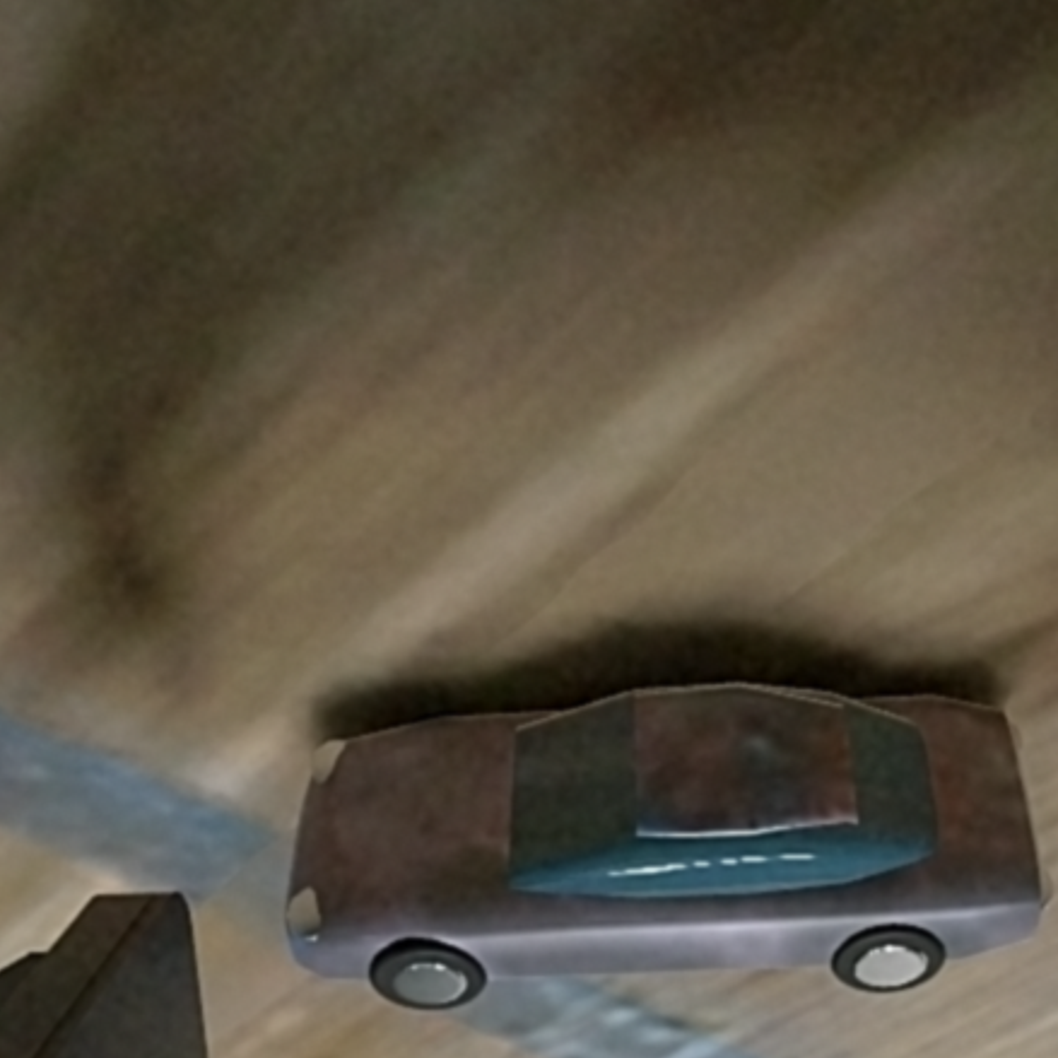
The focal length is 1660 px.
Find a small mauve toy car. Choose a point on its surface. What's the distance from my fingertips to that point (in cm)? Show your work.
Where the fingertips would meet: at (678, 946), depth ~ 15.4 cm
Small mauve toy car: at (502, 810), depth ~ 15.7 cm
Ahead = object depth - fingertip depth = 15.7 - 15.4 = 0.3 cm
Right of the fingertips ~ -1.7 cm
Down from the fingertips ~ -1.2 cm
Distance = sqrt(ahead**2 + right**2 + down**2) = sqrt(0.3**2 + (-1.7)**2 + (-1.2)**2) = 2.1 cm
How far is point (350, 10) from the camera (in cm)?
11.4
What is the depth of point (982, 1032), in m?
0.225
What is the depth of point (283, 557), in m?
0.153
